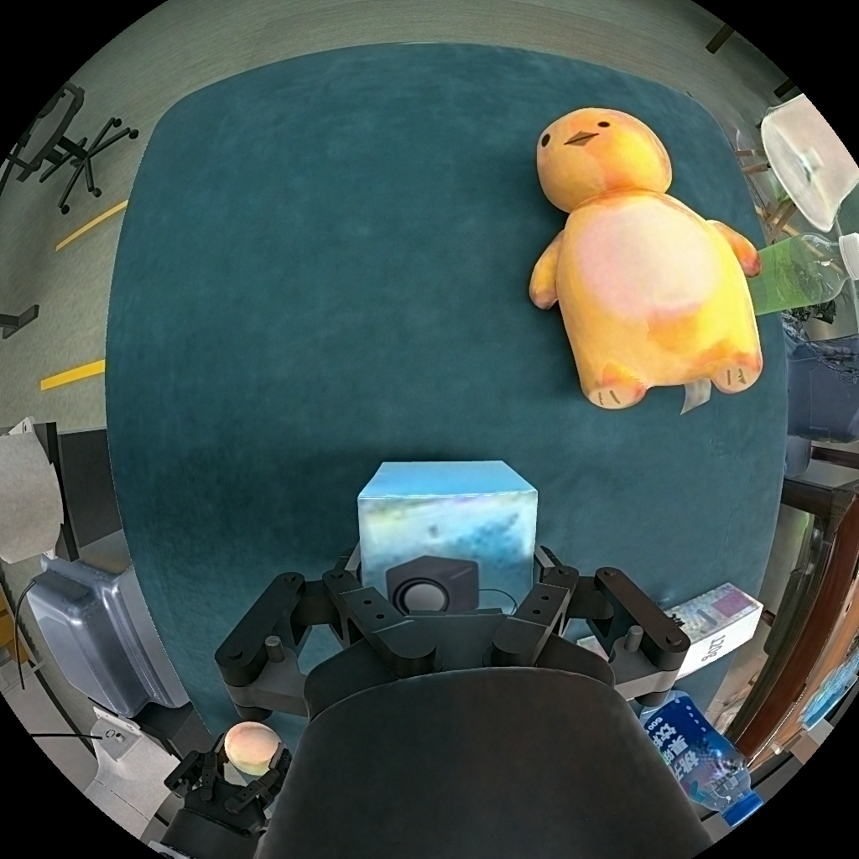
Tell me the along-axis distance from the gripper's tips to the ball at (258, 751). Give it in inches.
0.3 inches

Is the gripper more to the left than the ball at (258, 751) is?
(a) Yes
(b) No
(b) No

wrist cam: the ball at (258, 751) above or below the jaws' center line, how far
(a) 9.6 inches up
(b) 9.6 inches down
(b) 9.6 inches down

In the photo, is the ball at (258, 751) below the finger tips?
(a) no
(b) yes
(b) yes

